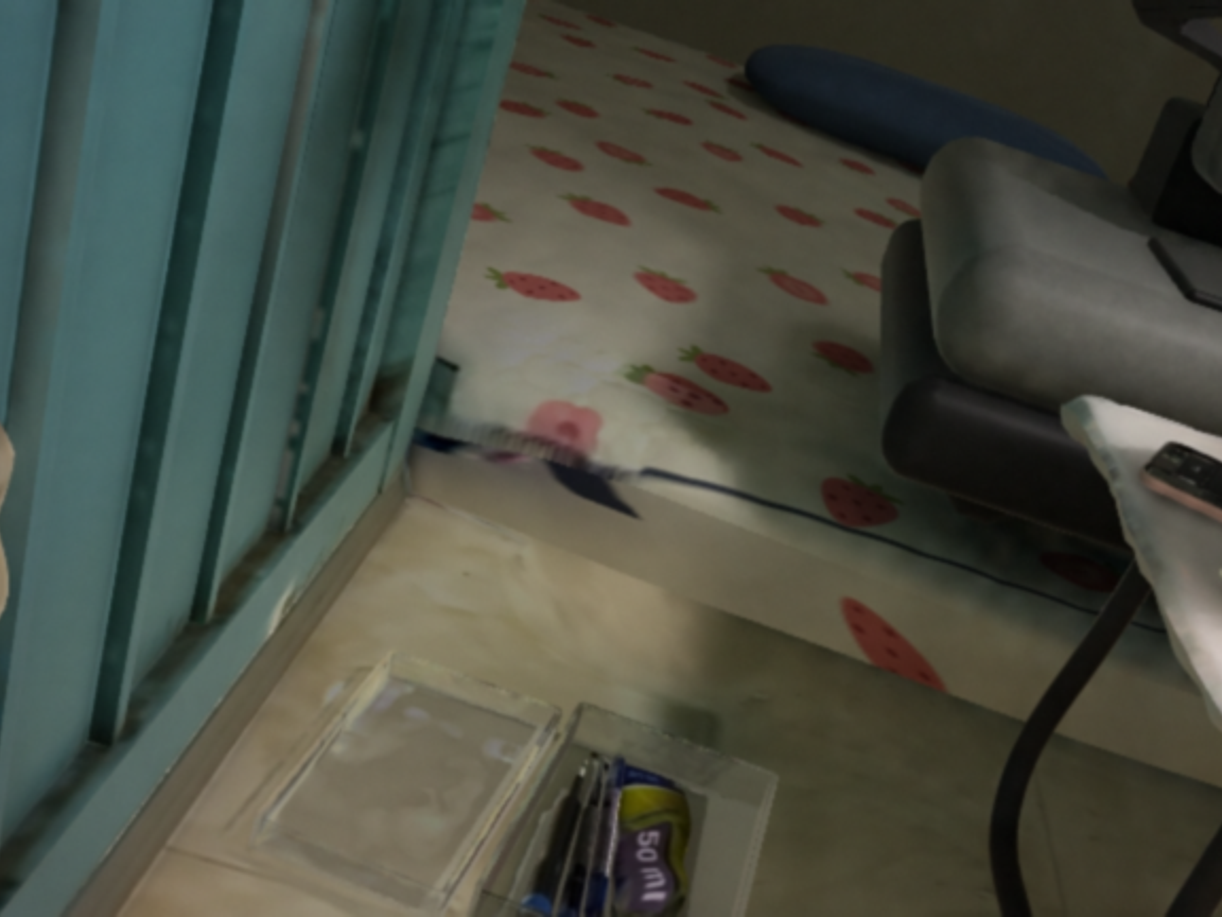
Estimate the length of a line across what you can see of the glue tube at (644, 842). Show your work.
True size ≈ 3.7 cm
Edges: (615, 840), (686, 845)
Size in pixels = √((686 - 615)² + (845 - 840)²) = 71 px
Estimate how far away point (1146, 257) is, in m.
0.98
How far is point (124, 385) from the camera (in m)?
0.50
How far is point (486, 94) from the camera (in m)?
0.87
